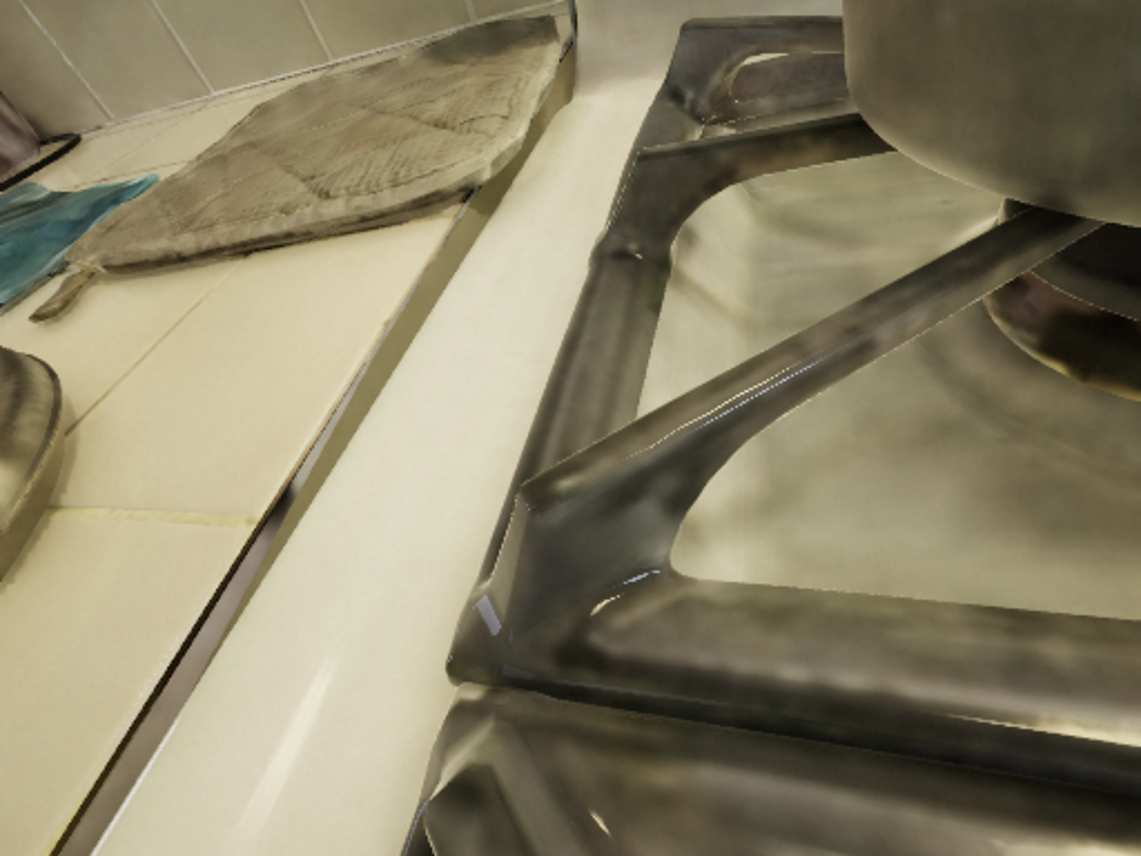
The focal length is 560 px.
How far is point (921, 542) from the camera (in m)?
0.11
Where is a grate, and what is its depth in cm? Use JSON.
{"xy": [544, 605], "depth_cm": 7.5}
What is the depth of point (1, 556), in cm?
11.0
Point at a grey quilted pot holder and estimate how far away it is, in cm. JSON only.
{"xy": [388, 141], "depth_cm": 19.9}
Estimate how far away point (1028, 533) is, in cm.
10.4
